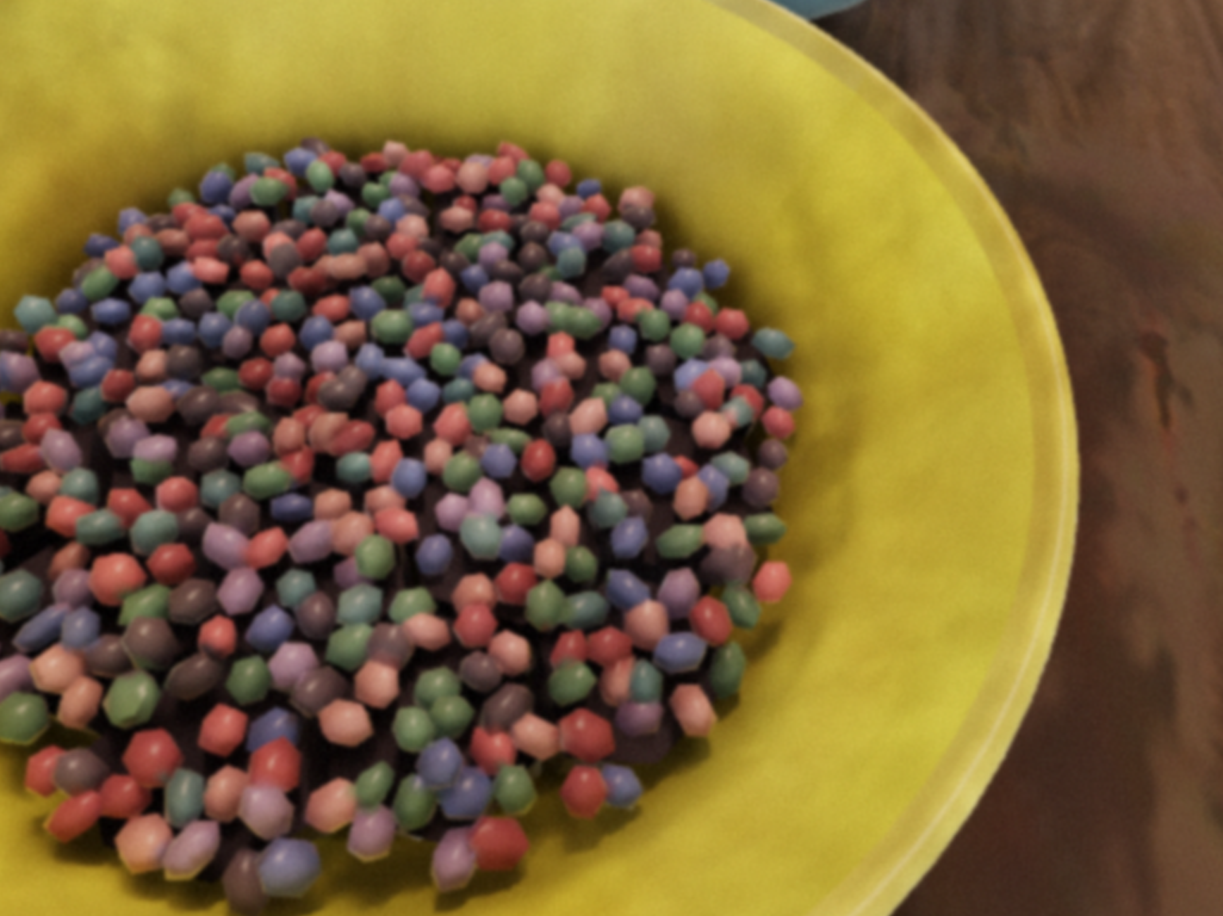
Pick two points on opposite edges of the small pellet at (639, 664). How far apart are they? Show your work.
Physical span ~ 3.0 cm
Endpoints: (604, 801), (661, 584)
Span in the image = sqrt((661 - 604)**2 + (801 - 584)**2) = 224 px
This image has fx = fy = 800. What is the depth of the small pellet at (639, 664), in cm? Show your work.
Depth = focal length * physical span / span in the image = 800 * 3.0 / 224 = 10.7 cm
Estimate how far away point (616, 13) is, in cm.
14.9
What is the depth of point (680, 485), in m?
0.117
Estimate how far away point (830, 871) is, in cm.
6.7
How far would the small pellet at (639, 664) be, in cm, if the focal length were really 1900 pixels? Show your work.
Depth = focal length * physical span / span in the image = 1900 * 3.0 / 224 = 25.4 cm
